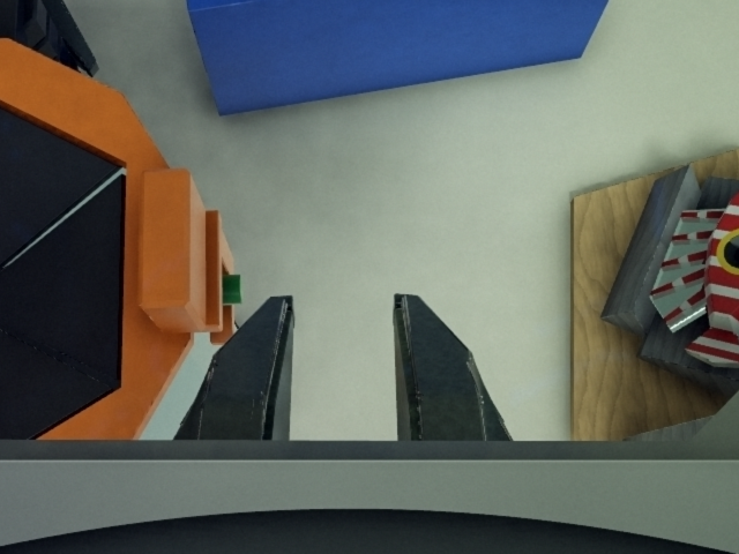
1. what depth is the orange black polygonal ring @ (87, 287) at
Measure in m. Digits only.
0.184
2. What's the depth of point (91, 55) in this frame (m)? Digits only.
0.268
3. Please report the distance between the lens and point (337, 24). Measure in m. Digits only.
0.284
4. Need depth of point (412, 356) from the camera. Measure in m. Digits only.
0.118
